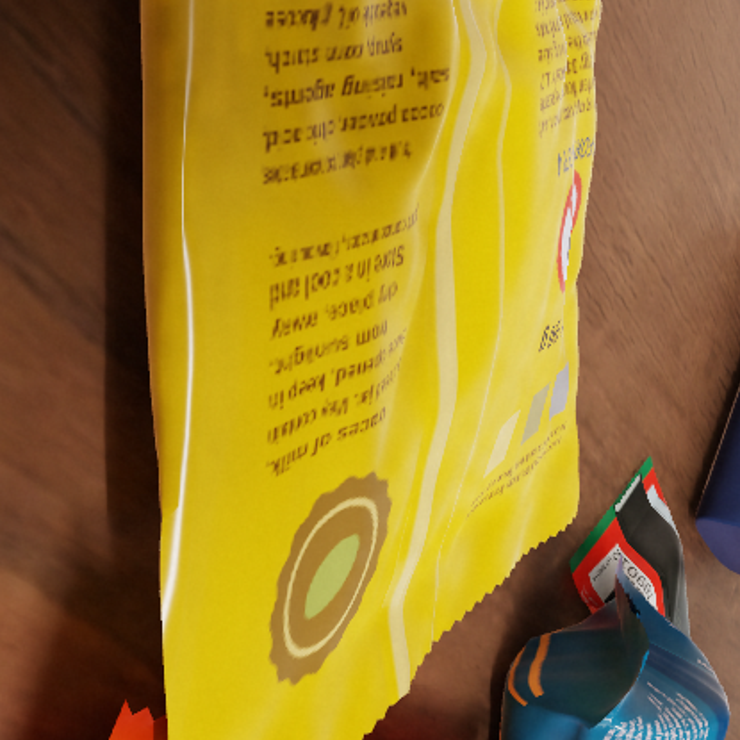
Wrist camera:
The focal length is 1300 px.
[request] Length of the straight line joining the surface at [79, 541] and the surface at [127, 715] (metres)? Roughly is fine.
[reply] 0.03
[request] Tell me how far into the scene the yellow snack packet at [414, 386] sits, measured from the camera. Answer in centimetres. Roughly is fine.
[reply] 15
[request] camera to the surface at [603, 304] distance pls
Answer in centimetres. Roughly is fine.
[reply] 24
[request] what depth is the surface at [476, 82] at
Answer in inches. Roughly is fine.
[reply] 5
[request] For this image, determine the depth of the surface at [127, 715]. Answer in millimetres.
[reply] 121
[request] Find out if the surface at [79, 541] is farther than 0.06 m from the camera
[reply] yes
